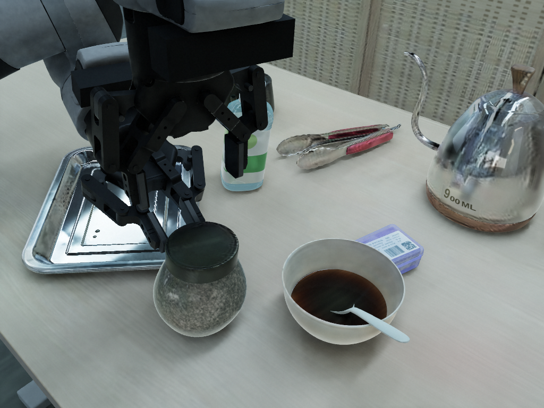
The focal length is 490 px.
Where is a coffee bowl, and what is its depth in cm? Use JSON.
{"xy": [345, 269], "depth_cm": 53.1}
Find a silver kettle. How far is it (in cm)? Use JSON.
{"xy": [462, 186], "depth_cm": 60.7}
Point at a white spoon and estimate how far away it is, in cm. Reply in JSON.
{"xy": [380, 326], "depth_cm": 41.2}
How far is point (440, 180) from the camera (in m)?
0.635
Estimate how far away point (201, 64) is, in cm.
29.3
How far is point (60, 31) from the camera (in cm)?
49.0
